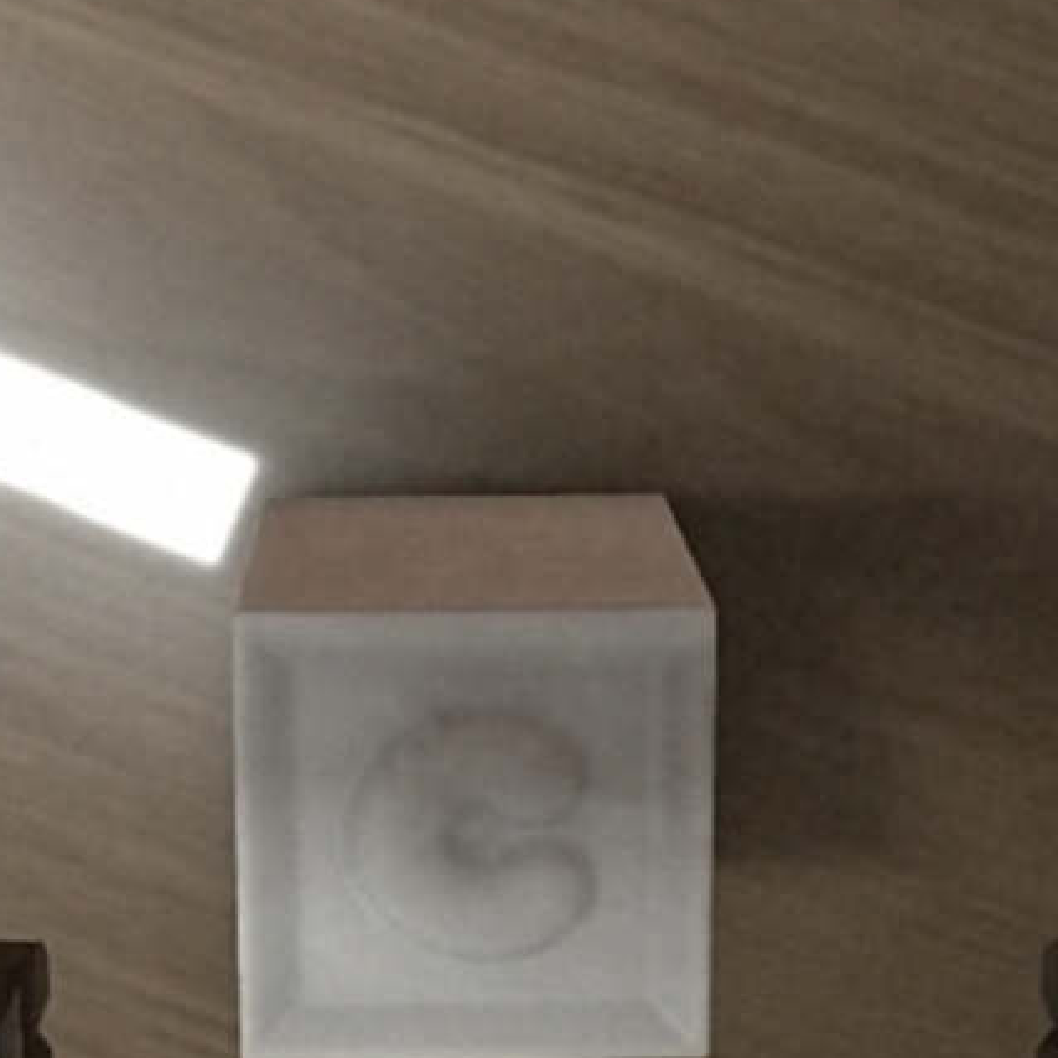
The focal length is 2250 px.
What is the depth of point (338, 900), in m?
0.242
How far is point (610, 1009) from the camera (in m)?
0.244
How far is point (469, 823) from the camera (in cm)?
24.1
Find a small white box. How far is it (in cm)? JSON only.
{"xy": [432, 903], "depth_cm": 24.0}
